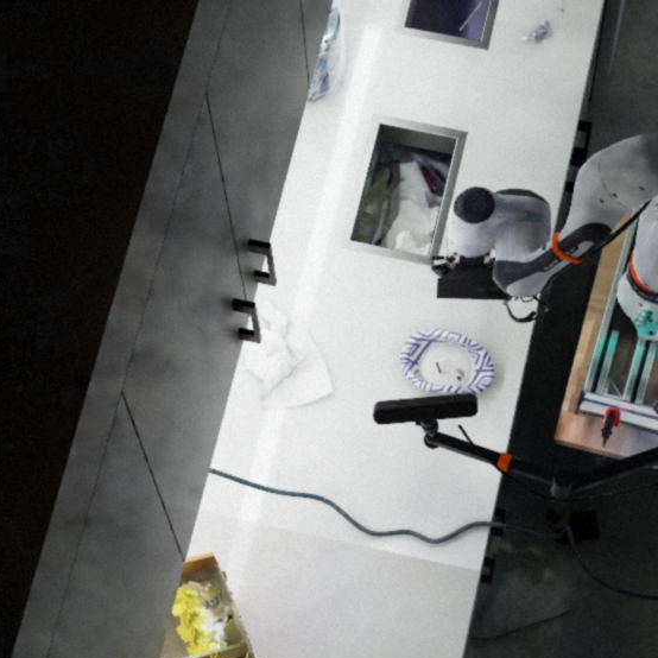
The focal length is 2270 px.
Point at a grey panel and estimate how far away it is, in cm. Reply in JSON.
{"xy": [189, 393], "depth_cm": 323.6}
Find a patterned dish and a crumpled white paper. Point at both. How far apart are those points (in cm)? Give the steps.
Patterned dish: at (419, 349), depth ≈ 423.7 cm
Crumpled white paper: at (291, 371), depth ≈ 424.0 cm
Difference across the image ≈ 24.3 cm
Depth difference = 424.0 − 423.7 = 0.3 cm
Total distance = √(difference across the image² + depth difference²) = √(24.3² + 0.3²) = 24.3 cm
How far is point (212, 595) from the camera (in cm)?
379.9
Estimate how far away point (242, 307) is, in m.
3.440
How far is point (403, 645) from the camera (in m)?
4.060
